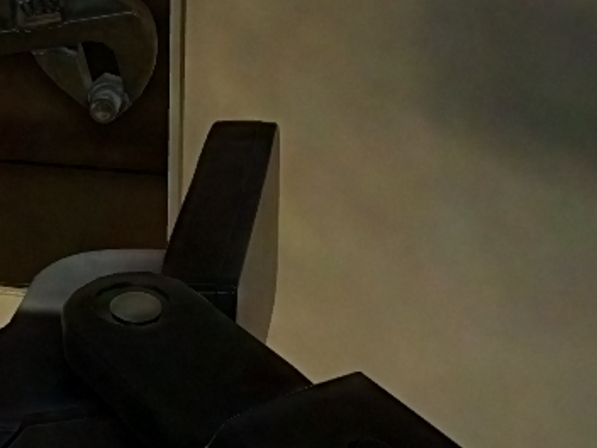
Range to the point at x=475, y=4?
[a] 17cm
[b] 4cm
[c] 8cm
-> a
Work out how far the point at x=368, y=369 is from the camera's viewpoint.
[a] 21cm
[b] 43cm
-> a
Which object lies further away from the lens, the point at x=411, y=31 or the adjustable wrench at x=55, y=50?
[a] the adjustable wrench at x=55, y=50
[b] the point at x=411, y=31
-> a
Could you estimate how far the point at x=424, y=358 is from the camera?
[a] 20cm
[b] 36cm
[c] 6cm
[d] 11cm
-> a
